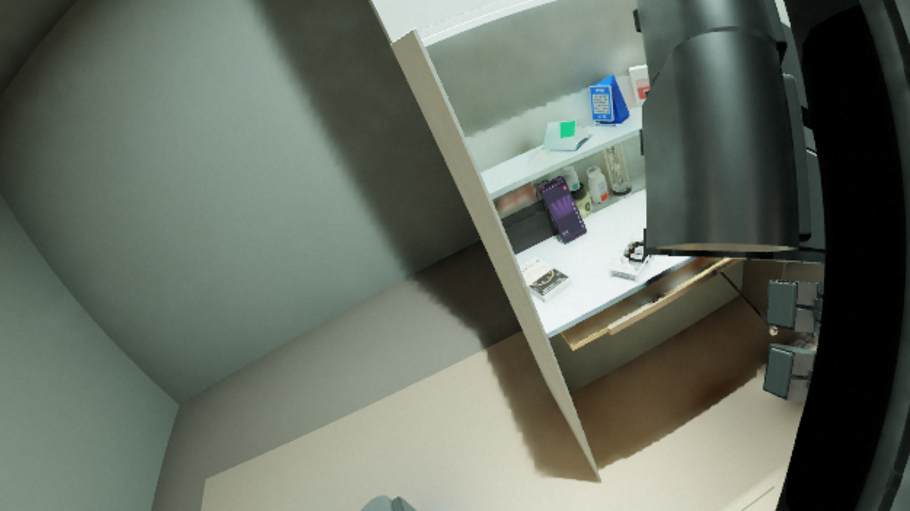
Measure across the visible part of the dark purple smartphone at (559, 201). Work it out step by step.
Physical size: about 16.2 cm
Edge pixels: (549, 180), (576, 238)
Size in the image = sqrt((576 - 549)^2 + (238 - 180)^2) = 64 px
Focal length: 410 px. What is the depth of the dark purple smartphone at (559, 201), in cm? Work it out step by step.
Distance from the camera = focal length * physical size / size in the image = 410 * 16.2 / 64 = 103.8 cm
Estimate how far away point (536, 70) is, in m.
0.912
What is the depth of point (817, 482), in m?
0.017
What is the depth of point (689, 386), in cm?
145.1
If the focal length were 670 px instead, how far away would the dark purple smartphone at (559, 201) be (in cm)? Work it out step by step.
Distance from the camera = focal length * physical size / size in the image = 670 * 16.2 / 64 = 169.6 cm
